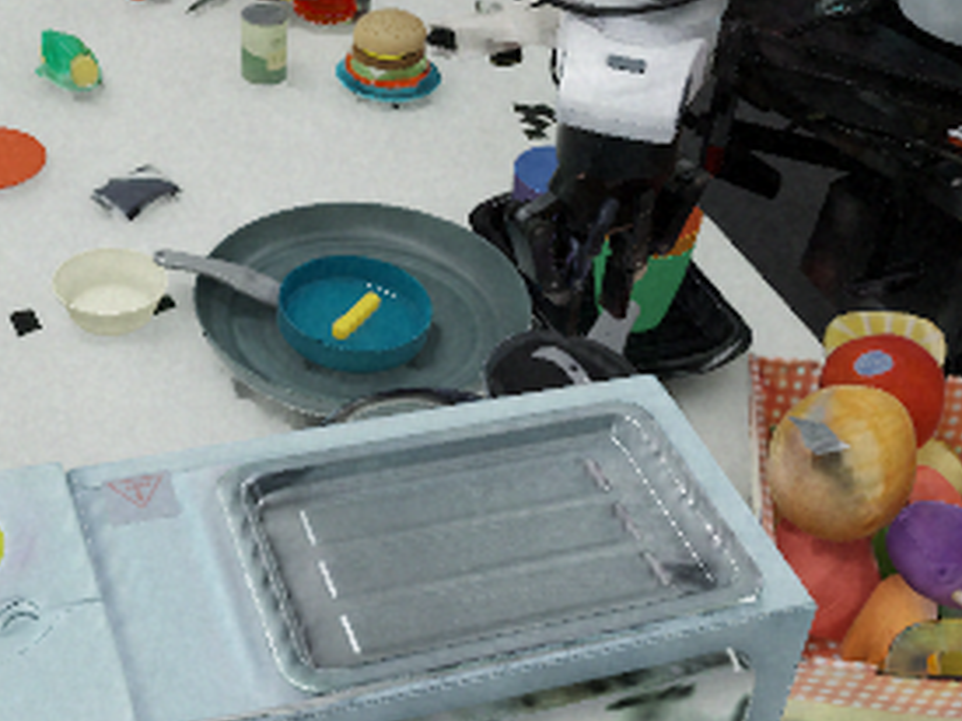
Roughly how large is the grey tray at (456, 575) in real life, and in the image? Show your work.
Real size ≈ 22.8 cm
Edge pixels: (249, 586), (702, 489)
Size in the image = √((702 − 249)² + (586 − 489)²) = 463 px
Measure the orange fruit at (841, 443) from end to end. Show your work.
Real size ≈ 8.9 cm
Edge pixels: (841, 385), (841, 541)
Size in the image = 541 − 385 = 156 px
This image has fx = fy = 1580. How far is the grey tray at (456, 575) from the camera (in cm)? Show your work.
Depth = focal length × real size ÷ size in the image = 1580 × 22.8 ÷ 463 = 77.8 cm
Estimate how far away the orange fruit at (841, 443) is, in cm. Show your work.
Depth = focal length × real size ÷ size in the image = 1580 × 8.9 ÷ 156 = 90.1 cm
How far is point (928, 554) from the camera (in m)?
0.888
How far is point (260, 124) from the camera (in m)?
1.416
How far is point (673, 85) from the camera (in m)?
0.816
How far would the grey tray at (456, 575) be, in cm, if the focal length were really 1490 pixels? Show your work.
Depth = focal length × real size ÷ size in the image = 1490 × 22.8 ÷ 463 = 73.4 cm
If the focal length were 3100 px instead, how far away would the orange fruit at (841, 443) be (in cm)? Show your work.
Depth = focal length × real size ÷ size in the image = 3100 × 8.9 ÷ 156 = 176.9 cm
